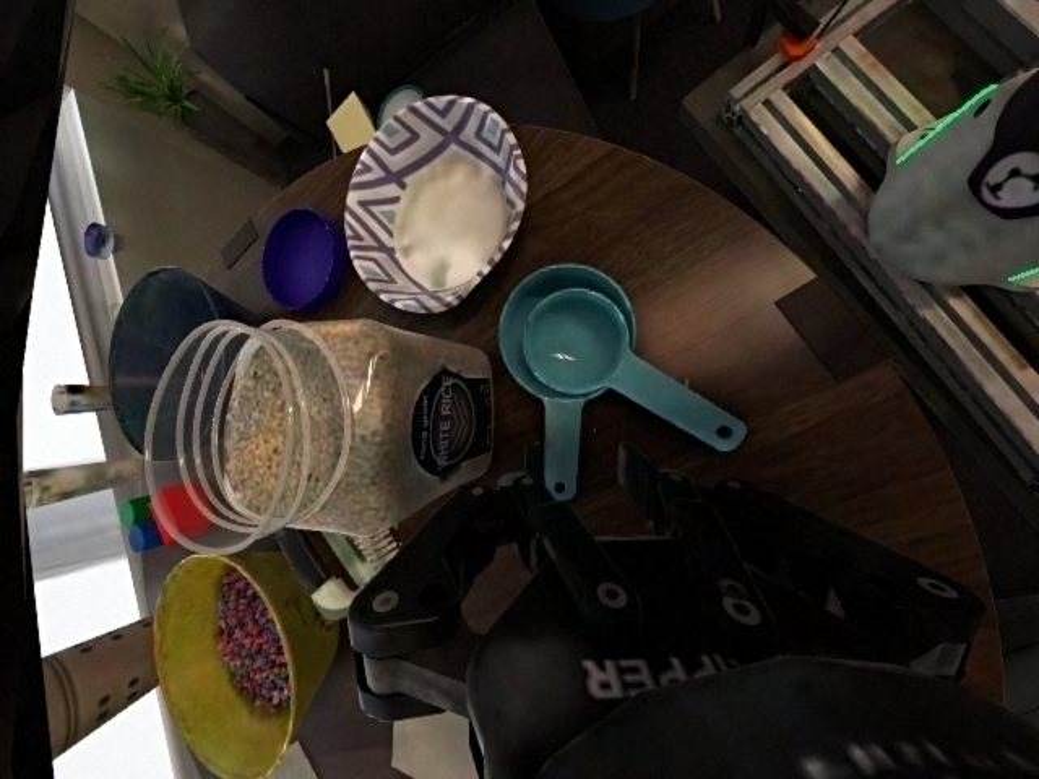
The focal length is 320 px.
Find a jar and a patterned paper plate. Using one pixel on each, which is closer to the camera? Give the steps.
Jar: at (190, 438), depth: about 14.6 cm
Patterned paper plate: at (419, 250), depth: about 26.8 cm
Depths: 14.6 < 26.8
Closer to the camera: jar
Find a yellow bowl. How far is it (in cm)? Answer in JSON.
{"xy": [192, 692], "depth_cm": 28.7}
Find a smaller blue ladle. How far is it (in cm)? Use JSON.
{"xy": [593, 351], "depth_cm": 21.5}
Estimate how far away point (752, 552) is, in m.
0.11
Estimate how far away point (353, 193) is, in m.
0.25
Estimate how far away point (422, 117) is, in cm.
23.5
